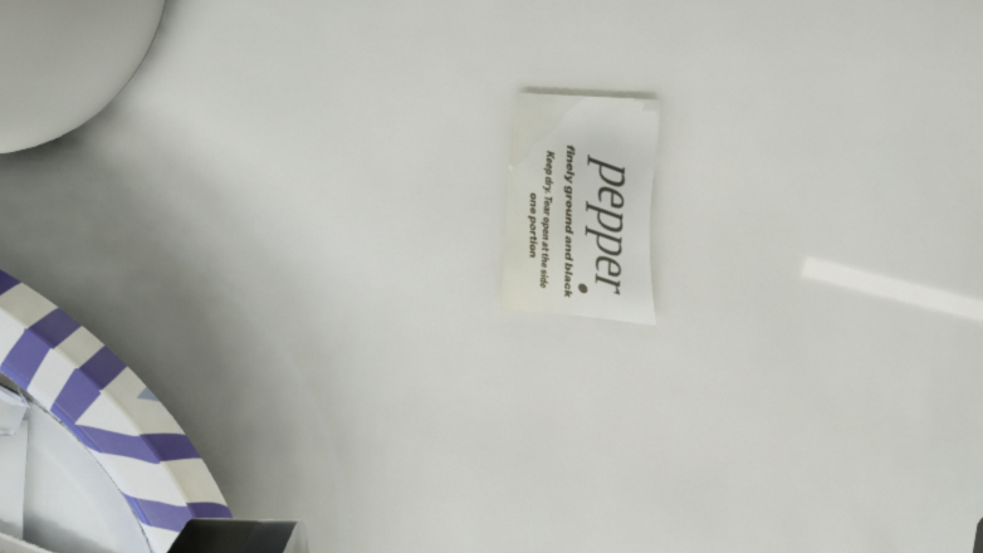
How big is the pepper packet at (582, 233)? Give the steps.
Real size ≈ 3.8 cm
Endpoints: (578, 315), (589, 97)
Size in the image = sqrt((589 - 578)^2 + (315 - 97)^2) = 218 px
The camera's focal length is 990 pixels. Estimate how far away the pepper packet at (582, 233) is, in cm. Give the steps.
Distance from the camera = focal length * real size / size in the image = 990 * 3.8 / 218 = 17.3 cm
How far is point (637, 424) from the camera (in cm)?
18.2
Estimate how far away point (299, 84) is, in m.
0.171
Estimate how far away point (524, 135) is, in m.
0.171
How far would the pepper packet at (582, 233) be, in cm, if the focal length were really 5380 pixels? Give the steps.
Distance from the camera = focal length * real size / size in the image = 5380 * 3.8 / 218 = 93.8 cm
